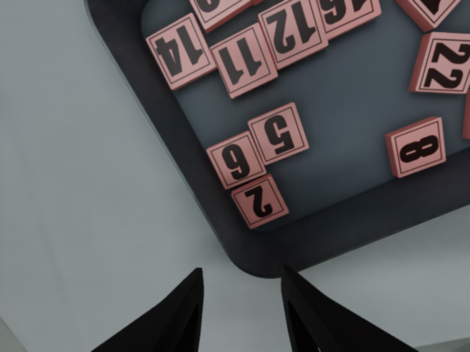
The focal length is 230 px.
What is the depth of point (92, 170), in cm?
16.4
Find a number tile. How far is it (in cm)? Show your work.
Position in the image: (236, 51)
Endpoints: (219, 71), (268, 50)
Apparent size = sqrt((268 - 219)^2 + (71 - 50)^2) = 53 px
Actual size ≈ 3.0 cm
Distance = focal length * actual size / apparent size = 230 * 3.0 / 53 = 13.0 cm
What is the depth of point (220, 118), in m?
0.147
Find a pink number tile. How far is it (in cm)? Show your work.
Position in the image: (251, 204)
Endpoints: (249, 182), (269, 221)
Apparent size = sqrt((269 - 249)^2 + (221 - 182)^2) = 44 px
Actual size ≈ 3.1 cm
Distance = focal length * actual size / apparent size = 230 * 3.1 / 44 = 16.2 cm
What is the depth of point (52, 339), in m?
0.214
